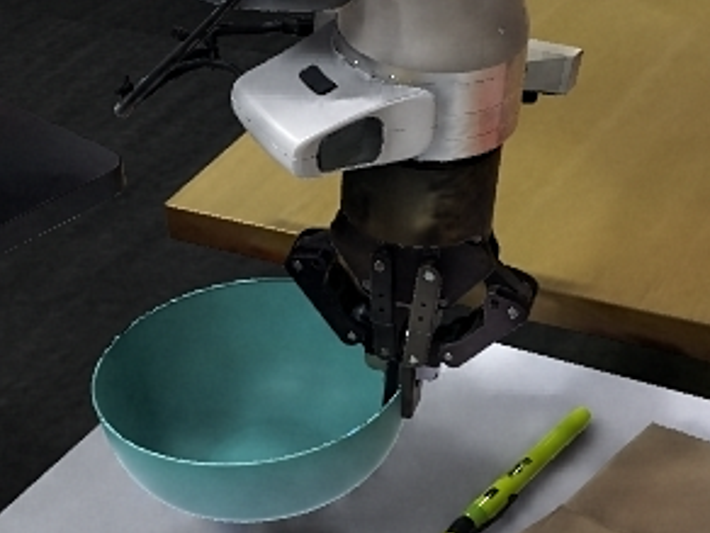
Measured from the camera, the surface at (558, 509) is 0.95 m away.
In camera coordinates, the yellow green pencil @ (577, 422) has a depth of 1.03 m.
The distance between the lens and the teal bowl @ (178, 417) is 0.99 m.
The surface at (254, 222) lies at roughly 1.29 m from the camera.
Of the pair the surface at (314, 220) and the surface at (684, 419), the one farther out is the surface at (314, 220).
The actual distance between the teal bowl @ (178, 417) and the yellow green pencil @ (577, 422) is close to 0.23 m.
